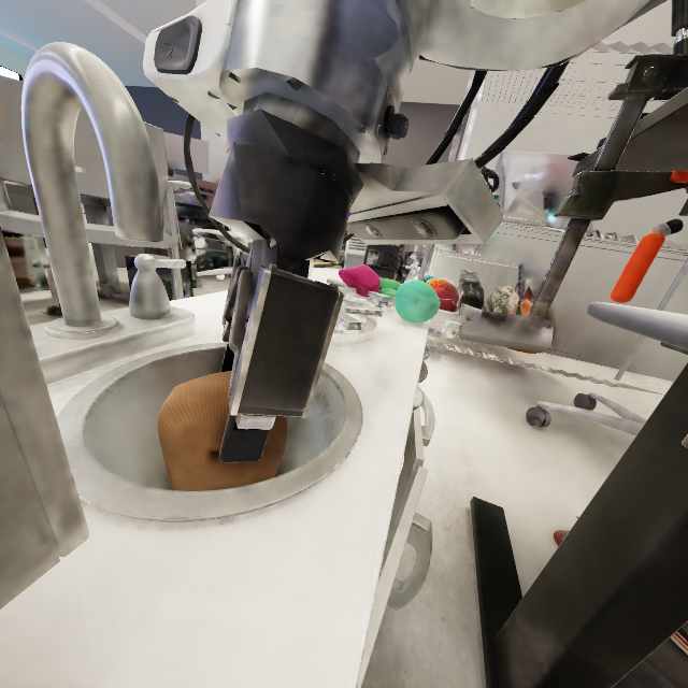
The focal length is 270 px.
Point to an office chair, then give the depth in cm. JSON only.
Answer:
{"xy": [669, 330], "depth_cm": 69.0}

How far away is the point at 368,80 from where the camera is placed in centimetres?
11.4

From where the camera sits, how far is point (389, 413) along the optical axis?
0.18 metres

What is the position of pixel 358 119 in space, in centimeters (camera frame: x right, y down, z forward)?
(0.6, -9.7, 11.8)

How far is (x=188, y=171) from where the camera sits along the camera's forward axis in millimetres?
219

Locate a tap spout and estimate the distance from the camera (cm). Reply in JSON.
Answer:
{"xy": [133, 208], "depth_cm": 12.2}

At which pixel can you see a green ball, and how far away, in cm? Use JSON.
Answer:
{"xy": [411, 296], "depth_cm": 37.4}

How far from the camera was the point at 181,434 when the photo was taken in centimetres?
14.4

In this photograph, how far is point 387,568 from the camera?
18.2 centimetres

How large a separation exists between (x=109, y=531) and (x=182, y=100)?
0.687 feet

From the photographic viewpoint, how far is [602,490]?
0.29m

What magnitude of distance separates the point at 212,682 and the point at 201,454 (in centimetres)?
9.7

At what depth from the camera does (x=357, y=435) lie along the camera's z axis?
0.15 metres

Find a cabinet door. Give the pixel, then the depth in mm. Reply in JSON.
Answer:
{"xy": [387, 591], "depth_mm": 170}

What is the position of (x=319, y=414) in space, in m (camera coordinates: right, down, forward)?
(-0.019, 0.056, 0.216)

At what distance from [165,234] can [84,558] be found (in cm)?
124.0

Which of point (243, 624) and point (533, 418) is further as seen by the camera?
point (533, 418)

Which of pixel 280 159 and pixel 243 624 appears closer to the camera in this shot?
pixel 243 624

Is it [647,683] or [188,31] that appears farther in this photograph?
[647,683]

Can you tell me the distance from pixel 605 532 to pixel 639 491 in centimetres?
5.7

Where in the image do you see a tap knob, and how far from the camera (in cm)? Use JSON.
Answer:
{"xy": [142, 287], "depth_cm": 22.0}

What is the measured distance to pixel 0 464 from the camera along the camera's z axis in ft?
0.07
